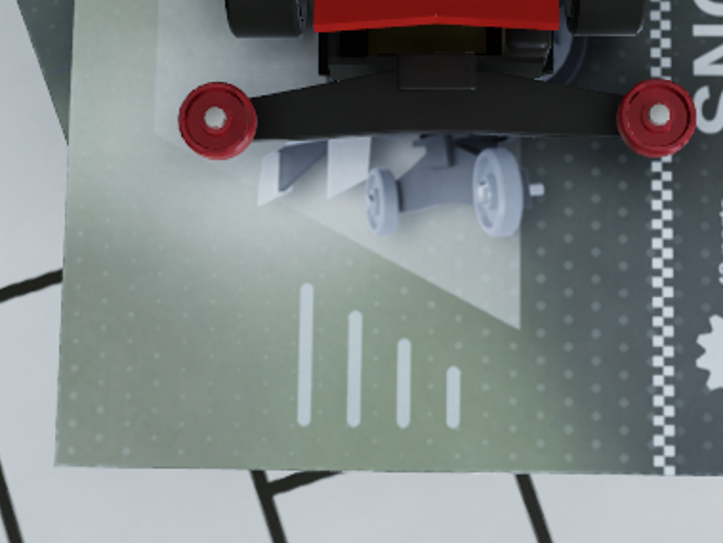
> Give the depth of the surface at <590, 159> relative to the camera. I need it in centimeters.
About 25.3 centimeters from the camera.
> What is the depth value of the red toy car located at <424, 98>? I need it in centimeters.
About 24.2 centimeters from the camera.
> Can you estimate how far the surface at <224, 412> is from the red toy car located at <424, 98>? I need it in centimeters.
About 6.7 centimeters.
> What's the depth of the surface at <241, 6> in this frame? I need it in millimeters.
It's 239 millimeters away.
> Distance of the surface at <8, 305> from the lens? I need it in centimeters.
Its depth is about 38.4 centimeters.
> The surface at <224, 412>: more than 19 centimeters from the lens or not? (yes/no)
yes
